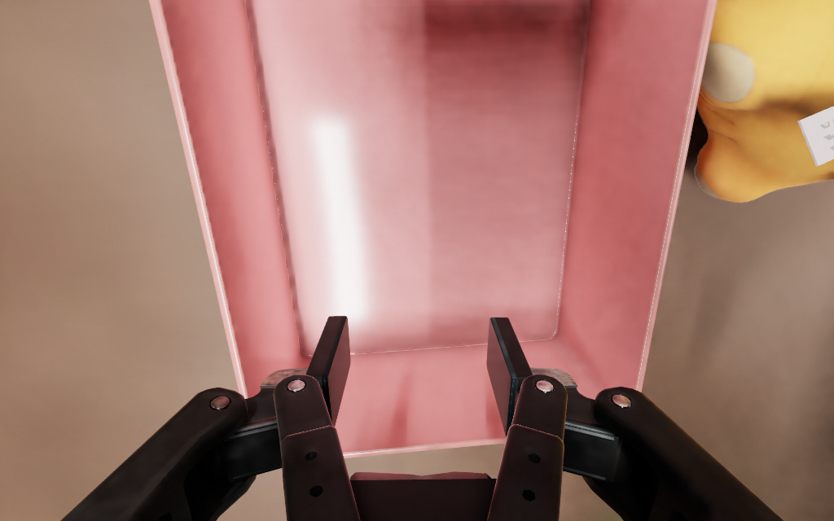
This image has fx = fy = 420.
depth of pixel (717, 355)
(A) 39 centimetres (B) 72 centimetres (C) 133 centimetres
(A) 39 centimetres
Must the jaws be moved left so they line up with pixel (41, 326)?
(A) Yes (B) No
(A) Yes
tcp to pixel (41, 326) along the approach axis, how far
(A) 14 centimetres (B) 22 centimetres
(A) 14 centimetres
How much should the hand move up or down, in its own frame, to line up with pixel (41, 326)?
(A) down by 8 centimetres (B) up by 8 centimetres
(A) down by 8 centimetres
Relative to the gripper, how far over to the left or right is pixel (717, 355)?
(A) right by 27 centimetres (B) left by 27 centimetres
(A) right by 27 centimetres
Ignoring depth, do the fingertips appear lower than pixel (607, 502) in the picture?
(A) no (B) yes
(A) no
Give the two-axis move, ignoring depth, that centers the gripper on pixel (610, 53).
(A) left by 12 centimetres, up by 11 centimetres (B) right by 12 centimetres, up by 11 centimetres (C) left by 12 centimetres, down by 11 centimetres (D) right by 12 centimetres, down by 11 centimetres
(B) right by 12 centimetres, up by 11 centimetres
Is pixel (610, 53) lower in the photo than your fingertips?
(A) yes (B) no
(B) no
